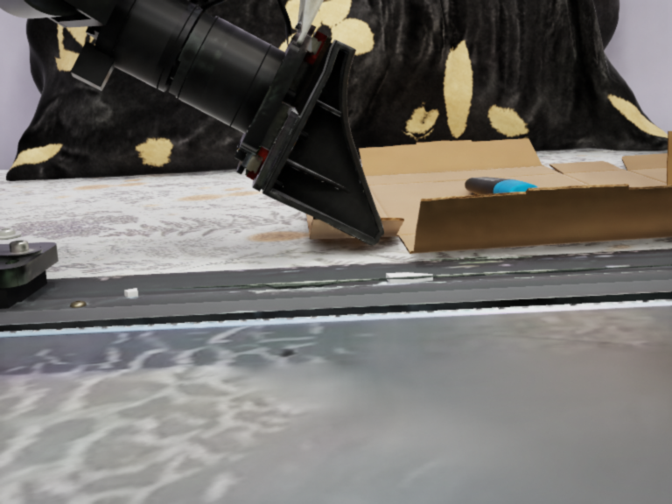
Work out how far the point at x=377, y=348 is from the camera's viewpoint. Measure in millimetres.
426 mm
What is the depth separation between the point at x=509, y=332 and the point at x=435, y=284, the farther of the two (millimetres)?
92 mm
Which lies at the greater depth: the point at x=322, y=26 or the point at x=112, y=52?
The point at x=322, y=26
Kindly provide the distance between the point at x=472, y=120 and the point at x=435, y=284. Measure in millimetres.
619 mm
